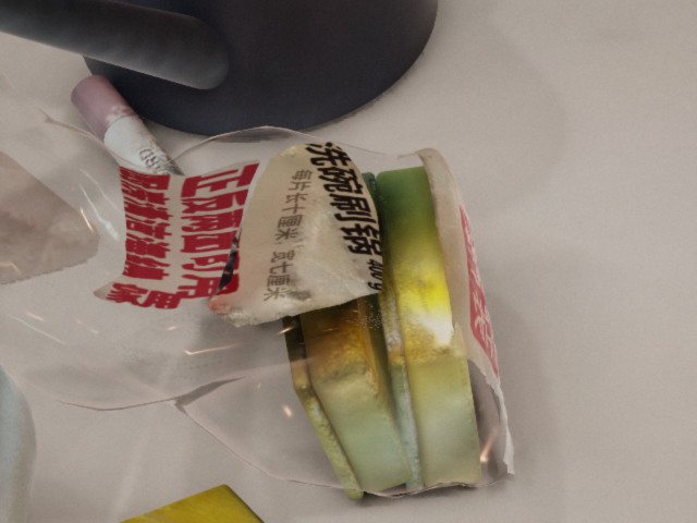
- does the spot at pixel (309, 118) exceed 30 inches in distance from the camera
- Yes
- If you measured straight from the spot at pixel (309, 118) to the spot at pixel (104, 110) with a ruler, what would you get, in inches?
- 3.2 inches
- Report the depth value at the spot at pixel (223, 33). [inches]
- 41.9 inches
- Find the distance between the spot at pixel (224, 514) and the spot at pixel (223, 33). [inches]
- 8.7 inches
